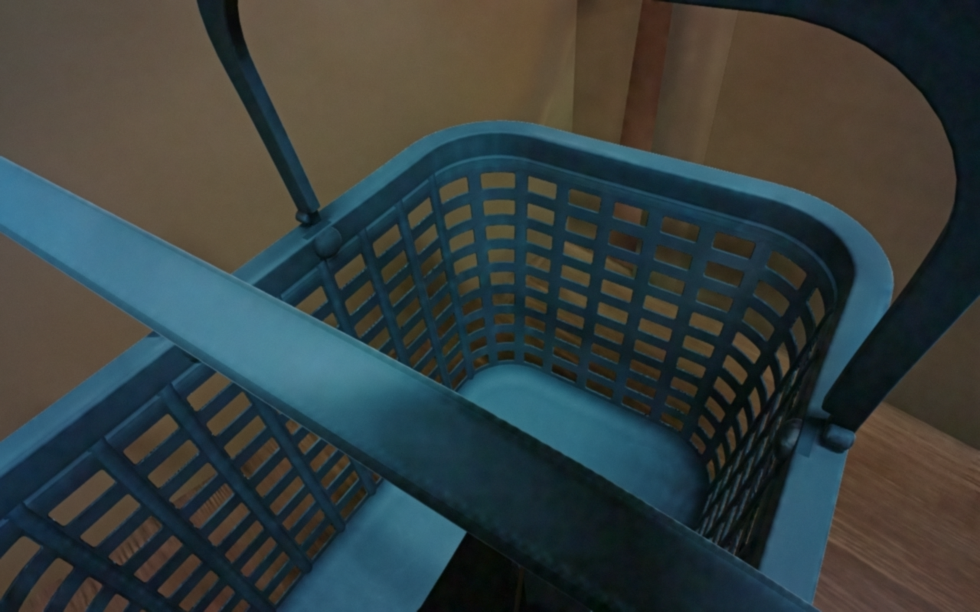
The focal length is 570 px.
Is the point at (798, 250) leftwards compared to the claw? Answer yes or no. No
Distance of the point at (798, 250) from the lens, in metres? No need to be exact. Roughly 0.33m
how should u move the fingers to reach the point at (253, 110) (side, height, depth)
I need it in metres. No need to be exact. Left: 0.13m, up: 0.05m and forward: 0.21m
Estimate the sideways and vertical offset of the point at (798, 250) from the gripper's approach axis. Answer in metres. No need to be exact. Right: 0.16m and down: 0.03m
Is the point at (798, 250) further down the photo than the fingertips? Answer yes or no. No
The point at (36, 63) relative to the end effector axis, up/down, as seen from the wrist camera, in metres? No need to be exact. Up: 0.07m
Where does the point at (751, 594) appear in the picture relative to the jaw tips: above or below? Below
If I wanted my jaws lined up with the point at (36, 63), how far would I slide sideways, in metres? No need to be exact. Left: 0.26m
